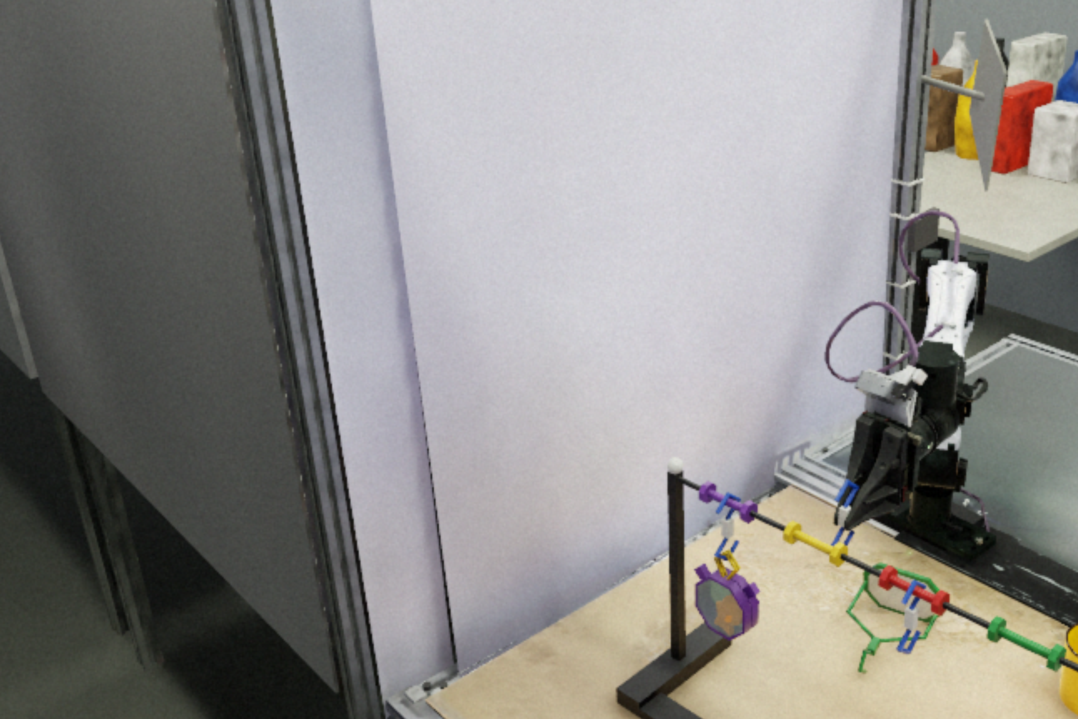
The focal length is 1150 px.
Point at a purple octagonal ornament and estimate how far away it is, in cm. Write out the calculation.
Location: (723, 606)
Edges: (711, 572), (747, 631)
Size in the image = sqrt((747 - 711)^2 + (631 - 572)^2) = 69 px
Actual size: about 8.1 cm
Distance from the camera = focal length * actual size / size in the image = 1150 * 8.1 / 69 = 135.0 cm
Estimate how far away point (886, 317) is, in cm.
204.3
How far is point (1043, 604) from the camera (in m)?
1.613
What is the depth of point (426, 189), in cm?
129.2
